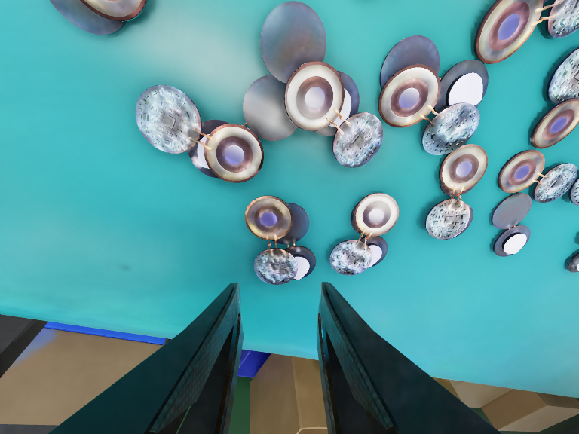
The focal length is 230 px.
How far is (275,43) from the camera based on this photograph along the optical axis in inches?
3.31

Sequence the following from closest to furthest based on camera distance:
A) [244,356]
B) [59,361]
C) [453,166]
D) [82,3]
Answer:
[82,3] → [453,166] → [59,361] → [244,356]

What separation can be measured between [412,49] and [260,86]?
6.2cm

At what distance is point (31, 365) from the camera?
0.640 metres

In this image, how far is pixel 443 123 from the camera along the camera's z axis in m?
0.106

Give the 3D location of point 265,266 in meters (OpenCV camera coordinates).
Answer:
(-0.013, 0.027, 0.129)

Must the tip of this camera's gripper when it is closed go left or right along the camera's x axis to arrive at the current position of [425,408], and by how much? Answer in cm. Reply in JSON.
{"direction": "right", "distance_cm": 2.8}

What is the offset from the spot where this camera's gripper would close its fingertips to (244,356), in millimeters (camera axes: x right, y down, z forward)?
(-209, 630, 1010)

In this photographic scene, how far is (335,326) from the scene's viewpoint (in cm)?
6.6

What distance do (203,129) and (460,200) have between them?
136 millimetres

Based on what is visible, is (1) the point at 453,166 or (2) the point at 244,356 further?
(2) the point at 244,356

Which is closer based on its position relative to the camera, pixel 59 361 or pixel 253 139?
pixel 253 139

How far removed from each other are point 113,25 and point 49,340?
3.310ft

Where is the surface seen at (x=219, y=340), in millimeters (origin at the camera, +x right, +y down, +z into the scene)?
(-20, 35, 66)

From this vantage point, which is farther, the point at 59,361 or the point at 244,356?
the point at 244,356

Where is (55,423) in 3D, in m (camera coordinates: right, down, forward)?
(-0.583, 0.515, 0.578)

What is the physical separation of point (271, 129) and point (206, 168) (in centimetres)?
3.3

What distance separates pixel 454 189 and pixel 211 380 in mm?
142

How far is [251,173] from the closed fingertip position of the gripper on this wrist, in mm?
54

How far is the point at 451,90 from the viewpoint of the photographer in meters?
0.100

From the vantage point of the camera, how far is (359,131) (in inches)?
4.05

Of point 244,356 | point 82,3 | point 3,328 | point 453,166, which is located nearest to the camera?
point 82,3

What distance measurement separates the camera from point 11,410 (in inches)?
22.23

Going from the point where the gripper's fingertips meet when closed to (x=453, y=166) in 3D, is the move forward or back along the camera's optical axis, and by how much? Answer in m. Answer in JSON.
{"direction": "forward", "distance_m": 0.023}

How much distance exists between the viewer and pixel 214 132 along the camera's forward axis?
93 millimetres

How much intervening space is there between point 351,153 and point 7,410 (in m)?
0.979

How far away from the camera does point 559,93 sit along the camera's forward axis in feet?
0.359
